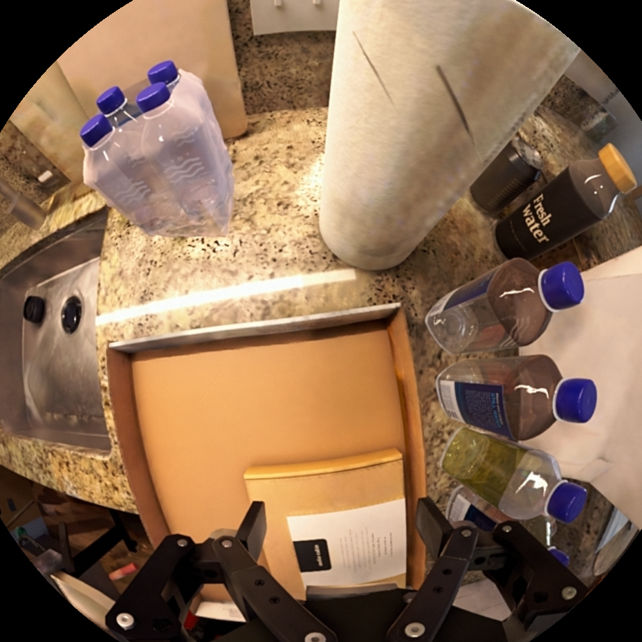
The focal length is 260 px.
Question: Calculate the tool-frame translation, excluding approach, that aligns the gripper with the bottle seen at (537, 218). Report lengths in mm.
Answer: 248mm right / 246mm up

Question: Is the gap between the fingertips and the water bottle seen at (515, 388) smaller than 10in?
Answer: Yes

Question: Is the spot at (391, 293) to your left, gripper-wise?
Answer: No

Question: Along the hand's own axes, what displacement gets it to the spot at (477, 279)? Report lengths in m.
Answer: 0.126m right / 0.156m up / 0.054m forward

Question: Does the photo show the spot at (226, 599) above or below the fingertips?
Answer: Below

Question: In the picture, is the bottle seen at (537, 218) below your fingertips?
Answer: No

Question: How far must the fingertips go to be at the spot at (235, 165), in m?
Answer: Approximately 0.400m

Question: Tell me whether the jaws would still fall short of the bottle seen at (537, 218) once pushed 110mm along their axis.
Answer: No

